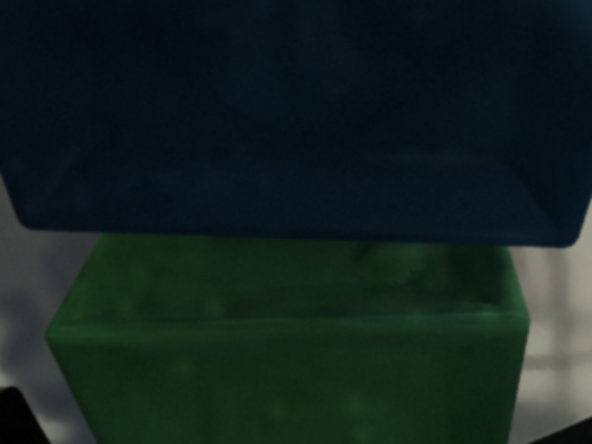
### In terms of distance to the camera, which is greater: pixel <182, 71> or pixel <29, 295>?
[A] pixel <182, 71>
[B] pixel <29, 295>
B

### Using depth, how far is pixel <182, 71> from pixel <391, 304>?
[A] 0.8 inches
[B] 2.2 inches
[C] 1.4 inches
C

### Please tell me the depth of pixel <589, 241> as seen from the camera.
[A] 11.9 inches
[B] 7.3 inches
B

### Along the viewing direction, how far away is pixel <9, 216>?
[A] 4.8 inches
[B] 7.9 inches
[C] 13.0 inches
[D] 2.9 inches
B

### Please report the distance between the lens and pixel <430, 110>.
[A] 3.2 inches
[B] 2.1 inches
B

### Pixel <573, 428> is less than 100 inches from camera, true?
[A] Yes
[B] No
A

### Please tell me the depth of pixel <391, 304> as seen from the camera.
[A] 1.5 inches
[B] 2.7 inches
B

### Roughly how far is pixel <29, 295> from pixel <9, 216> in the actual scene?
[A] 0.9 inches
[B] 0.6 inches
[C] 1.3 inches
C

